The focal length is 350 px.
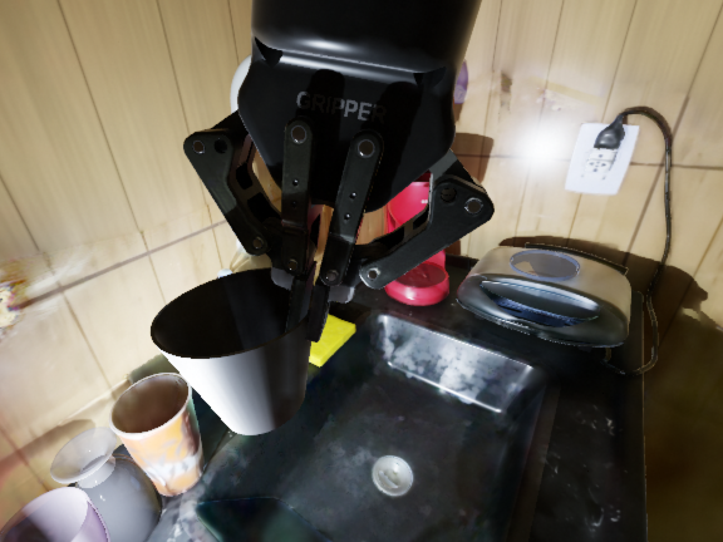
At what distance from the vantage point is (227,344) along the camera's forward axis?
23.2 centimetres

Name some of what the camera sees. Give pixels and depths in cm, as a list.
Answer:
- white wall outlet (596, 164): 64.9 cm
- black power plug (613, 139): 62.6 cm
- dark power cord (664, 259): 67.5 cm
- paper cup (158, 407): 39.5 cm
- sandwich toaster (585, 309): 57.2 cm
- tapered cylinder (264, 359): 16.0 cm

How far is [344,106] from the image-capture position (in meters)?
0.125

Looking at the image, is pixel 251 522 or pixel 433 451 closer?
pixel 251 522

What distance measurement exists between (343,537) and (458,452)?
21.4 cm

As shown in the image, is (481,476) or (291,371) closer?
(291,371)

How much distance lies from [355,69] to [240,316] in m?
0.175

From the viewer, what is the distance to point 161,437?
1.072 feet

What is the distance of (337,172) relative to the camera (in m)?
0.137

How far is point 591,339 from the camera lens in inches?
21.35

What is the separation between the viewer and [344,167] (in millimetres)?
130

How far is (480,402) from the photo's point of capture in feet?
2.064

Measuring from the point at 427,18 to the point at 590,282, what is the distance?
61.8 cm

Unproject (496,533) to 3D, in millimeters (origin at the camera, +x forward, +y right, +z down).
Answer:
(398, 142, 283)

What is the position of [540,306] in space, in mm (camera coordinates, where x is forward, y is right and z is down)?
(606, 282, 58)

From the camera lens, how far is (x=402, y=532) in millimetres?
461

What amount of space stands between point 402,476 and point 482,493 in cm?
10.8

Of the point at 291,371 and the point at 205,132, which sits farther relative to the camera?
the point at 291,371
